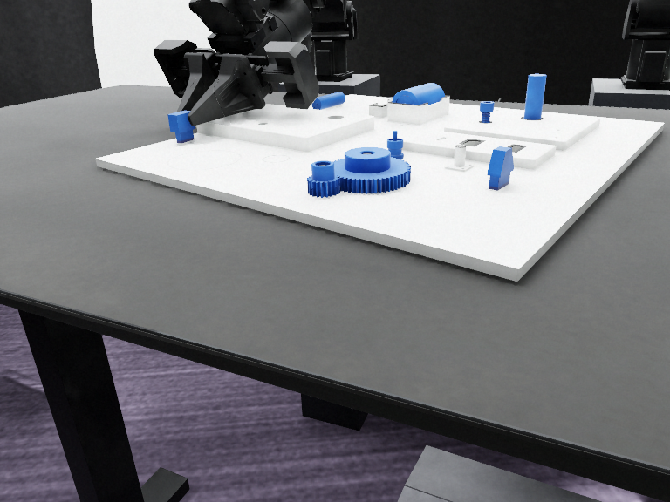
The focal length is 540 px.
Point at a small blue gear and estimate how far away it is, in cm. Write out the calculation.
Location: (320, 186)
Opposite edges: (307, 179), (340, 179)
Size in pixels = 340 - 307 = 33 px
Actual size: about 2.3 cm
Depth = focal length * actual size / size in pixels = 540 * 2.3 / 33 = 37.6 cm
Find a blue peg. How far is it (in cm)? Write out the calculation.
Location: (537, 91)
Opposite edges: (532, 120), (537, 74)
Size in pixels = sqrt((537 - 532)^2 + (120 - 74)^2) = 46 px
Actual size: about 4.2 cm
Depth = focal length * actual size / size in pixels = 540 * 4.2 / 46 = 49.3 cm
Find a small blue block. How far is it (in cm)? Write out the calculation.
Location: (496, 165)
Opposite edges: (495, 189), (506, 147)
Size in pixels = sqrt((506 - 495)^2 + (189 - 147)^2) = 43 px
Actual size: about 2.9 cm
Depth = focal length * actual size / size in pixels = 540 * 2.9 / 43 = 36.4 cm
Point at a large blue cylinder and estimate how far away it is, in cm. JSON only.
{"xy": [419, 97], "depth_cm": 55.8}
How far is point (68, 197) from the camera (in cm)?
41.2
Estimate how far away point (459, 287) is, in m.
0.268
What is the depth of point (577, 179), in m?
0.386
